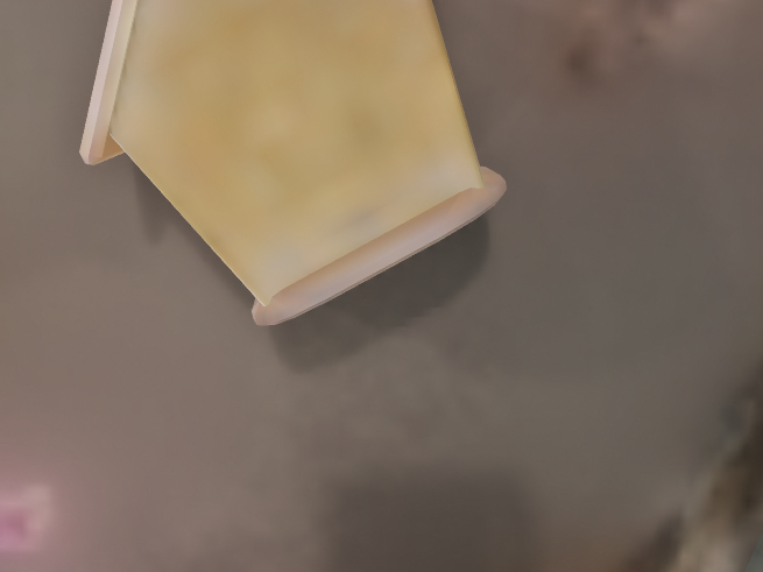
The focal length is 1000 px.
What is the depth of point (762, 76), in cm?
20.9
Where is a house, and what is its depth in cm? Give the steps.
Pixel: (313, 177)
Opposite edges: (85, 124), (468, 124)
Size in the image = 468 − 85 = 383 px
Physical size ≈ 6.4 cm
Distance from the camera = focal length × physical size / size in the image = 1000 × 6.4 / 383 = 16.7 cm
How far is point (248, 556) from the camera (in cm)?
23.2
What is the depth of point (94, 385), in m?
0.222
